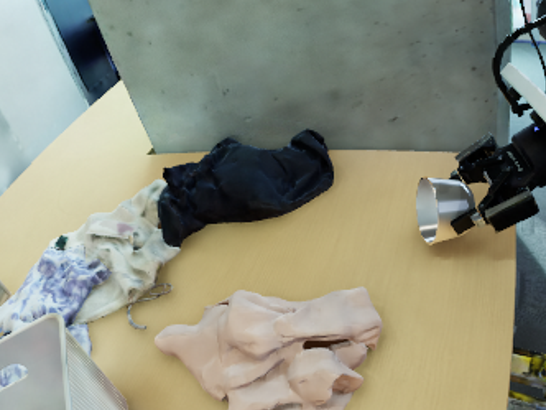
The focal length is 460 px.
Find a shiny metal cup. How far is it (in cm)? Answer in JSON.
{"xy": [433, 219], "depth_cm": 60.7}
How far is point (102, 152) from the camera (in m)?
1.094
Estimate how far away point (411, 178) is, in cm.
73.2
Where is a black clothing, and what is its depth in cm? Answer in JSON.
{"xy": [278, 188], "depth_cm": 74.9}
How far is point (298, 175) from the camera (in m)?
0.772
